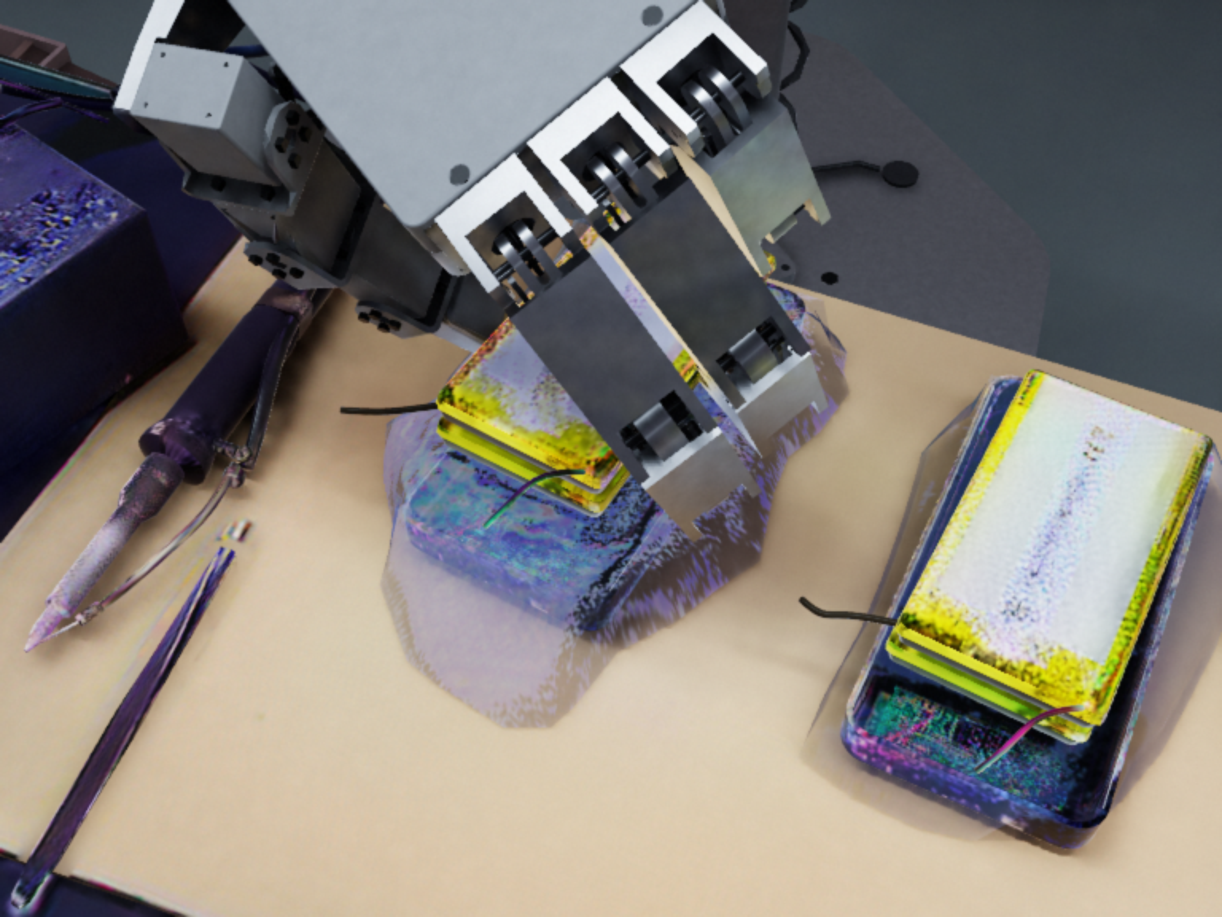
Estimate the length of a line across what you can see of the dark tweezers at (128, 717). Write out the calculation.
True size: about 12.2 cm
Endpoints: (15, 907), (229, 549)
Apparent size = sqrt((229 - 15)^2 + (907 - 549)^2) = 417 px
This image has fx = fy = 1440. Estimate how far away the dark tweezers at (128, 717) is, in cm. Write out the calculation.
Depth = focal length * true size / apparent size = 1440 * 12.2 / 417 = 42.1 cm
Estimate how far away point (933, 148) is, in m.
1.128
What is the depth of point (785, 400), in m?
0.393
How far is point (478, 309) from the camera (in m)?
0.453
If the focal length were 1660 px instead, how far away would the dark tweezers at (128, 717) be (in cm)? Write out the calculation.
Depth = focal length * true size / apparent size = 1660 * 12.2 / 417 = 48.6 cm
